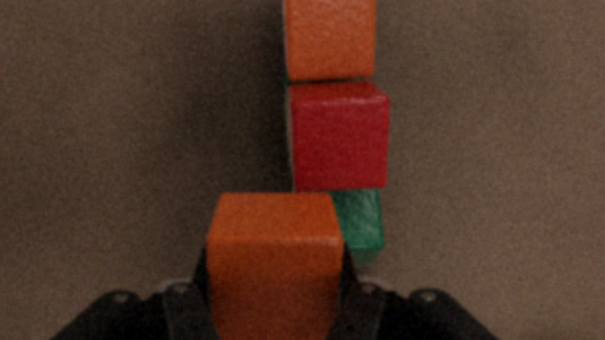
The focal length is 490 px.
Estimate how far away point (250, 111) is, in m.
0.360
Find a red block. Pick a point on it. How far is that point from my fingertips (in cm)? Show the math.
Where the fingertips would meet: at (275, 260), depth ≈ 21.2 cm
Red block: at (325, 148), depth ≈ 25.1 cm
Ahead = object depth - fingertip depth = 25.1 - 21.2 = 3.9 cm
Right of the fingertips ≈ 2.5 cm
Down from the fingertips ≈ -5.4 cm
Straight-line distance = sqrt(ahead^2 + right^2 + down^2) = sqrt(3.9^2 + 2.5^2 + (-5.4)^2) = 7.1 cm
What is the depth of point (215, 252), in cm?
17.4
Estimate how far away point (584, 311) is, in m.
0.311
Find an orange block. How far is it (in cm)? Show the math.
Pixel: (313, 48)
Opposite edges: (284, 33), (375, 28)
Size in the image = sqrt((375 - 284)^2 + (33 - 28)^2) = 91 px
Real size ≈ 5.0 cm
Depth = focal length * real size / size in the image = 490 * 5.0 / 91 = 26.9 cm
